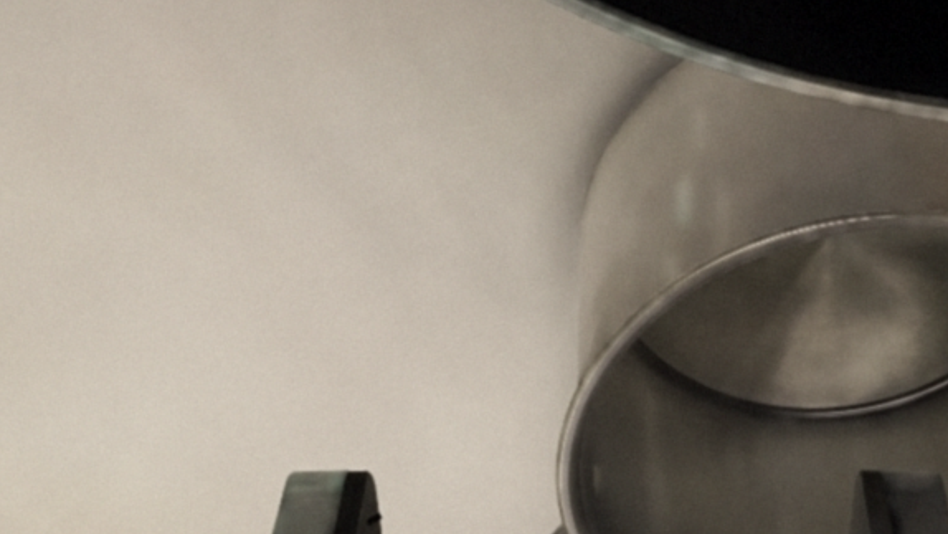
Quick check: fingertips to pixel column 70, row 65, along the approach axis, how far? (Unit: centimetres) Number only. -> 15.4
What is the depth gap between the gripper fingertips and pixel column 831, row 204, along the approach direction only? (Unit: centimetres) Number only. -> 9.7
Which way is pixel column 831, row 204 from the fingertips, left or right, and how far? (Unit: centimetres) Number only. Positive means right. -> 2.9
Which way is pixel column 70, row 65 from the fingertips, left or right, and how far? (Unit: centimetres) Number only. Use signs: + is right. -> -9.3
